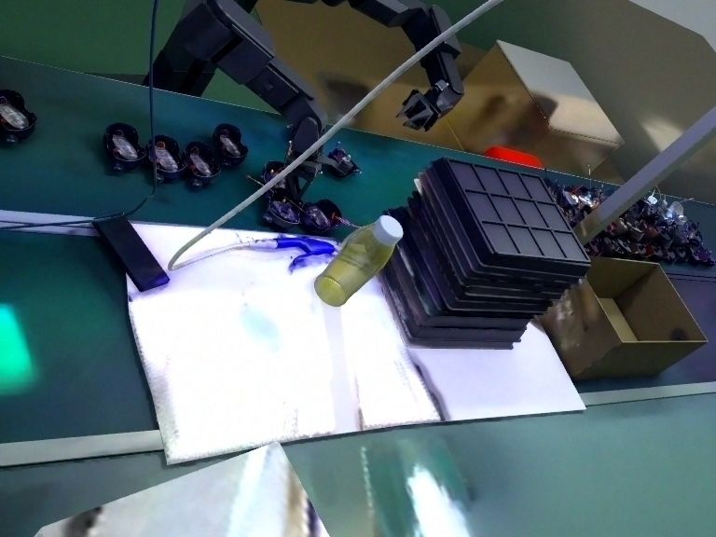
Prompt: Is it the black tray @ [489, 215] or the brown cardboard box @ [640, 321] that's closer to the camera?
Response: black tray

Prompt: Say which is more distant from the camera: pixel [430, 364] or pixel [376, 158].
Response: pixel [376, 158]

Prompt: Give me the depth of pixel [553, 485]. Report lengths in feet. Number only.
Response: 6.1

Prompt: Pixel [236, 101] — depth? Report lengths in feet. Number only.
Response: 11.2

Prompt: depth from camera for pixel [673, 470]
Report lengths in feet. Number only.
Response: 7.2

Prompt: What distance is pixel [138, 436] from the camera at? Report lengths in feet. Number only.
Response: 4.4

